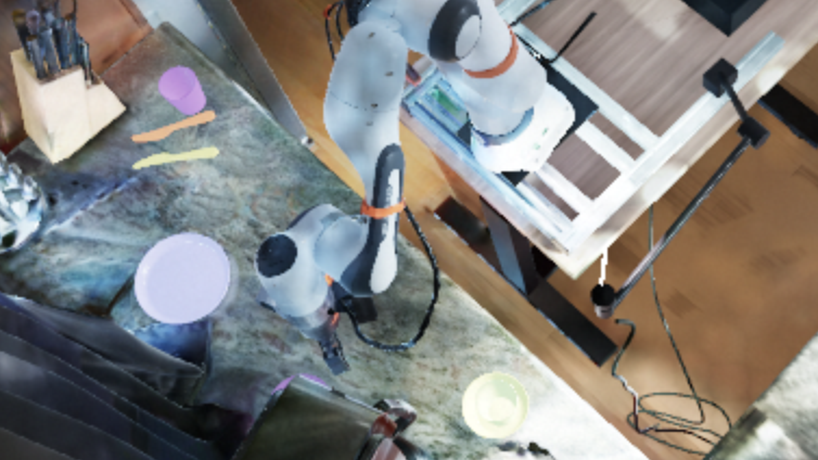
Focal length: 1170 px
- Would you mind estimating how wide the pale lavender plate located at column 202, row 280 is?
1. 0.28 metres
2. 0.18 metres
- 2
